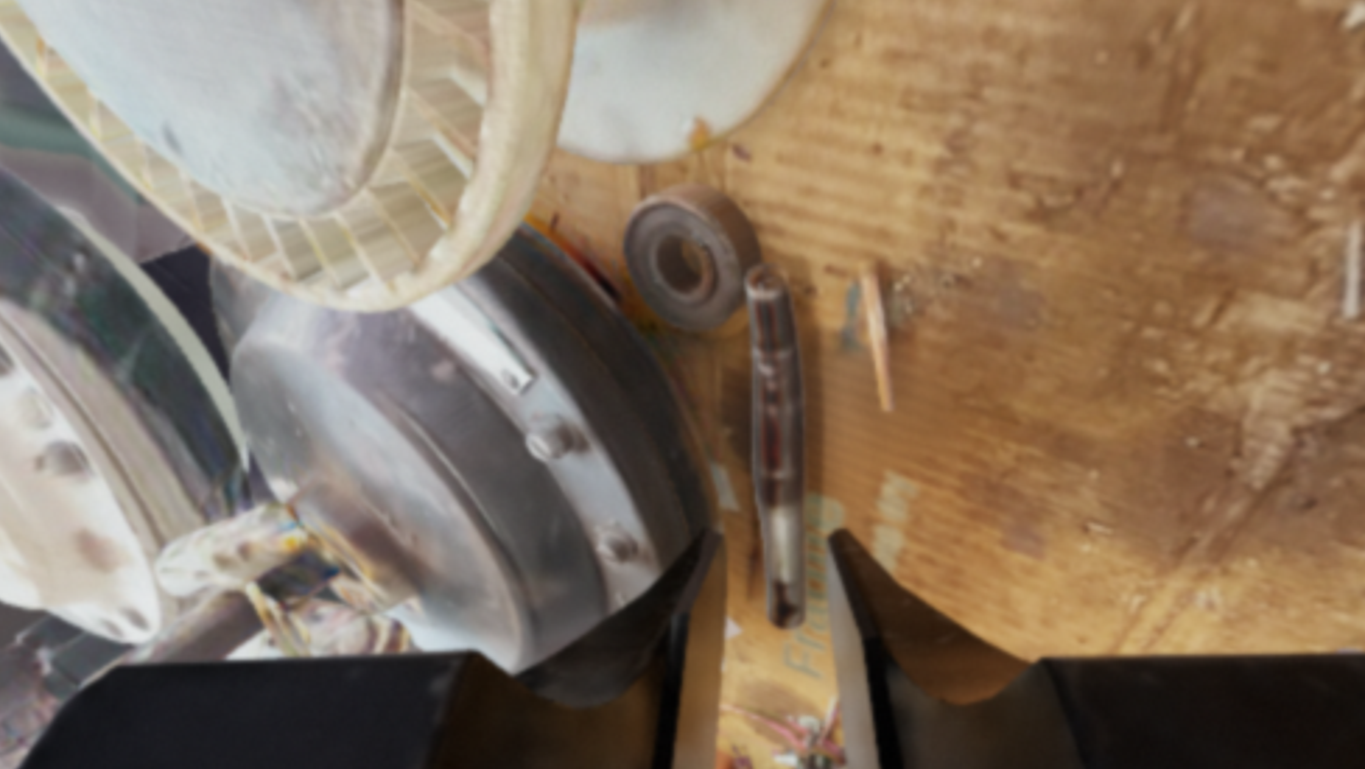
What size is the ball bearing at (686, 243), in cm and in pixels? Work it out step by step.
Real size: about 3.5 cm
Endpoints: (660, 190), (725, 321)
Apparent size = sqrt((725 - 660)^2 + (321 - 190)^2) = 146 px
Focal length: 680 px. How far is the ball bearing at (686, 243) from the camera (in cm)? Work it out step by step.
Depth = focal length * real size / apparent size = 680 * 3.5 / 146 = 16.3 cm
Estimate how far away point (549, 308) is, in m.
0.157
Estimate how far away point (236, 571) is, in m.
0.171
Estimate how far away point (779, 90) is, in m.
0.140
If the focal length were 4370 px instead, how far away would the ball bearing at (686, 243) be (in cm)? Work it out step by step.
Depth = focal length * real size / apparent size = 4370 * 3.5 / 146 = 104.8 cm
